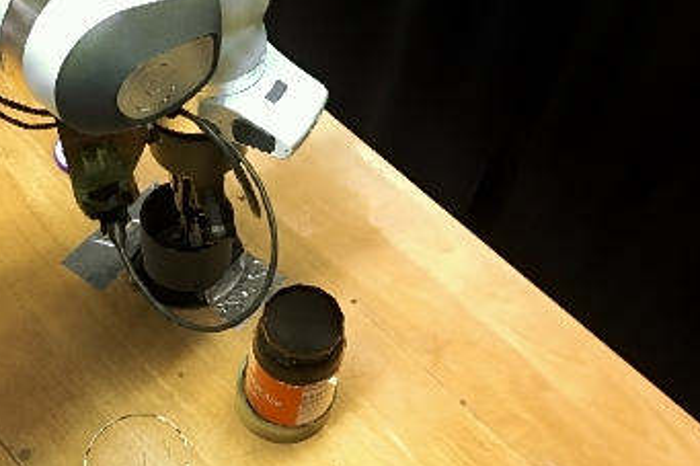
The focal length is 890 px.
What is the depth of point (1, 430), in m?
0.69
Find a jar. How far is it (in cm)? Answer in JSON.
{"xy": [288, 370], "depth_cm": 64.2}
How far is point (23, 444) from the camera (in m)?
0.69
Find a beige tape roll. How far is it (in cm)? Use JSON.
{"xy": [259, 430], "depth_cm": 71.4}
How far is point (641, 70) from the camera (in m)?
0.98
